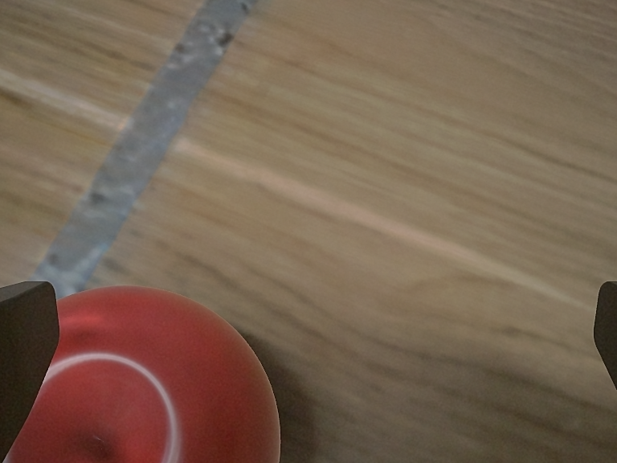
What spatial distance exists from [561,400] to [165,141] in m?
0.161

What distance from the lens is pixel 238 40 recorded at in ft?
0.849

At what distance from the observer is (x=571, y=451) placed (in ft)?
0.657

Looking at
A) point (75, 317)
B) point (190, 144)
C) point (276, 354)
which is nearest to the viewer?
point (75, 317)

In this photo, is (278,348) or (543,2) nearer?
(278,348)

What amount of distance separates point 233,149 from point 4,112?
0.088 m

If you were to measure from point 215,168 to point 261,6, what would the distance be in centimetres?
7.5

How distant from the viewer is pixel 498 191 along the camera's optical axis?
0.233 metres

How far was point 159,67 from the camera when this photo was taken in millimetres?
255

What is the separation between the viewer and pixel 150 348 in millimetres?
140

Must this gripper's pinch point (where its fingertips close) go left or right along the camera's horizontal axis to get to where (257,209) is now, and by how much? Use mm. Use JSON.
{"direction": "left", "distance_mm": 21}

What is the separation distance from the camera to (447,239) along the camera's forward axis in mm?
227

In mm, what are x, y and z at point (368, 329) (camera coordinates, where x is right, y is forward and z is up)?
(20, 215, -32)

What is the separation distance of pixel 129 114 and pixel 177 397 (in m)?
0.141

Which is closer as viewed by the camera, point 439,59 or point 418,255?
point 418,255

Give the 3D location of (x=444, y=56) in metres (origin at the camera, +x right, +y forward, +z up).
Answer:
(0.053, 0.255, 0.068)

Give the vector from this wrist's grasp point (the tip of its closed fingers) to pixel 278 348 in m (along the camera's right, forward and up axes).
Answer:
(-0.013, 0.107, -0.024)

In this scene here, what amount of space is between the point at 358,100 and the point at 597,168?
8.9 cm

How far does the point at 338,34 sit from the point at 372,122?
0.042 meters

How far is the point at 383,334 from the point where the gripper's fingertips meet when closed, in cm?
11.2

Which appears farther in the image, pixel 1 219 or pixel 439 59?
pixel 439 59

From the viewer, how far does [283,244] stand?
22.6 cm

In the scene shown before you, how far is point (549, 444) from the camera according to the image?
201 millimetres

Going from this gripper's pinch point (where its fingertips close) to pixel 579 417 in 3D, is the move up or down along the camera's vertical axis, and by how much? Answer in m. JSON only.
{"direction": "down", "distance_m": 0.044}

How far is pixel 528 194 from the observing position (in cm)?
23.3

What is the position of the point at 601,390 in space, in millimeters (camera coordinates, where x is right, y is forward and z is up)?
(92, 207, -50)

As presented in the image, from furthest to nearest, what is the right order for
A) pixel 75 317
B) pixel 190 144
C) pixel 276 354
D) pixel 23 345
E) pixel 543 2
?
1. pixel 543 2
2. pixel 190 144
3. pixel 276 354
4. pixel 75 317
5. pixel 23 345
